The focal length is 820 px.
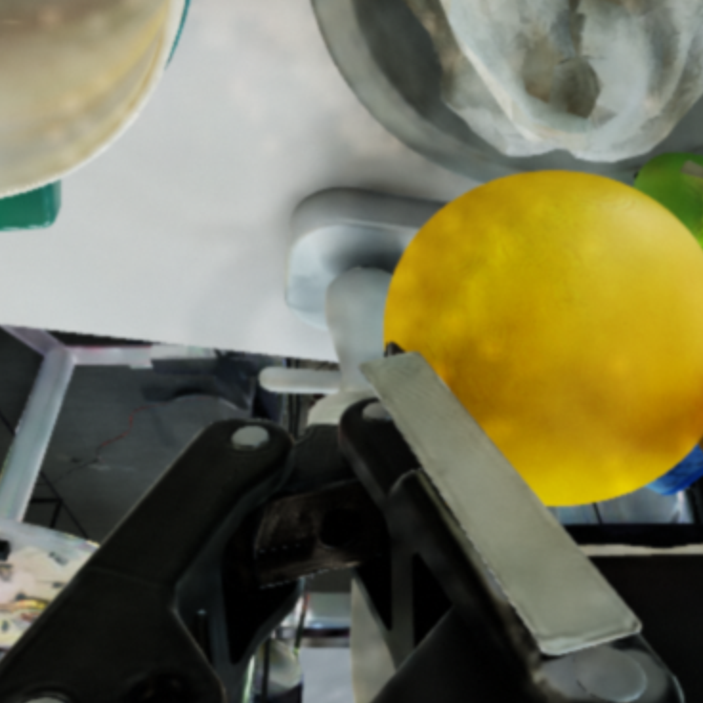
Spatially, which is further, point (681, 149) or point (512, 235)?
point (681, 149)

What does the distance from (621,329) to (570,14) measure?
104mm

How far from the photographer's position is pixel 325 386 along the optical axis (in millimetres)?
256

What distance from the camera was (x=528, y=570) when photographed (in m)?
0.075

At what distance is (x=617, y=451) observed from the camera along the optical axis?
0.132 meters

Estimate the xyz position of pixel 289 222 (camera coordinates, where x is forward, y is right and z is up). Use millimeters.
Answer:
(284, -21, 45)

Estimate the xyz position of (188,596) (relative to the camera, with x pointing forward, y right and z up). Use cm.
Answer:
(9.2, -1.8, -2.6)

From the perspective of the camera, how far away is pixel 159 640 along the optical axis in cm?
8.1

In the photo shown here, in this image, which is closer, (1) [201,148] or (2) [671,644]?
(2) [671,644]

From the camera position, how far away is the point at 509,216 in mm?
134

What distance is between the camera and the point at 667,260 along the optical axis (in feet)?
0.427

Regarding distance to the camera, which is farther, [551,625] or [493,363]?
[493,363]

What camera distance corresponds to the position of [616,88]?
190 mm

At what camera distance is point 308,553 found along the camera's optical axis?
116mm

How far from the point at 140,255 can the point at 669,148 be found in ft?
0.617

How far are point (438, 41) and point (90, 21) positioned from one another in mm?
102

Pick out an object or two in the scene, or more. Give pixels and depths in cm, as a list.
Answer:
- orange yellow ball (566, 371): 12.6 cm
